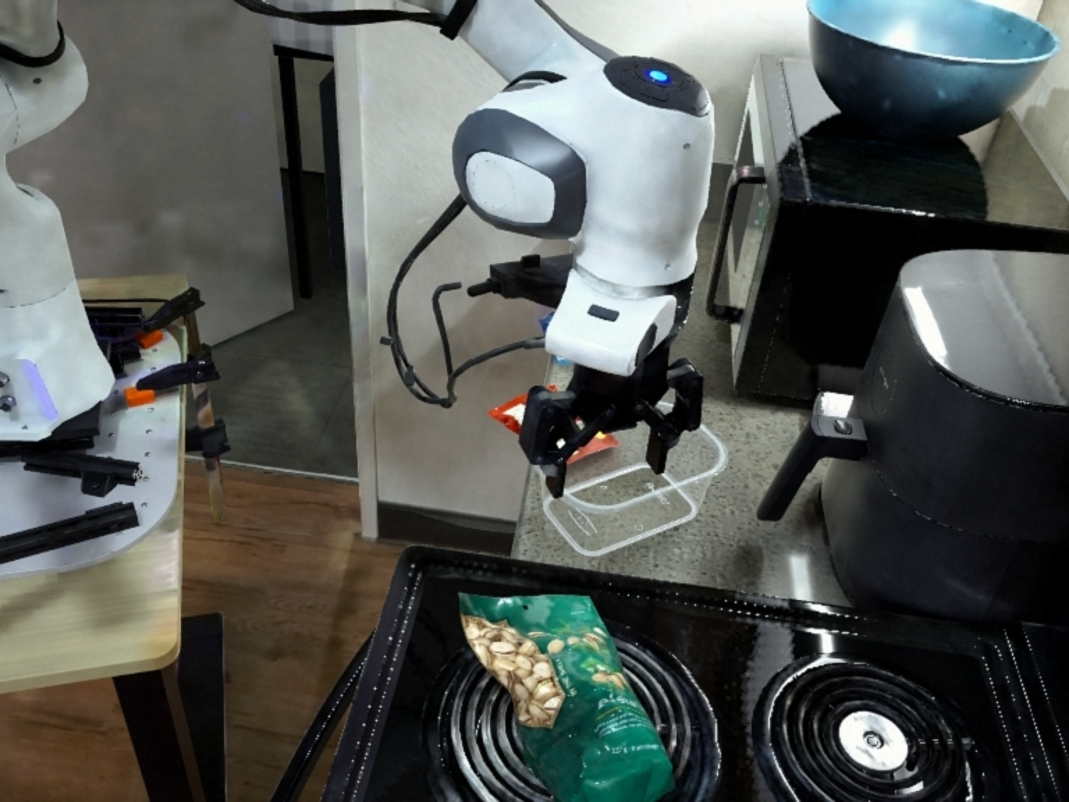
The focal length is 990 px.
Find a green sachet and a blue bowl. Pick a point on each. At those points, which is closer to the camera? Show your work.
Green sachet: pixel (590, 696), depth ≈ 71.8 cm
Blue bowl: pixel (874, 74), depth ≈ 110.4 cm
Comparison: 71.8 < 110.4
Answer: green sachet
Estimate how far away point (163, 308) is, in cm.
127.9
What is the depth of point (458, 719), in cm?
76.7
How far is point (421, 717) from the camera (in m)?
0.780
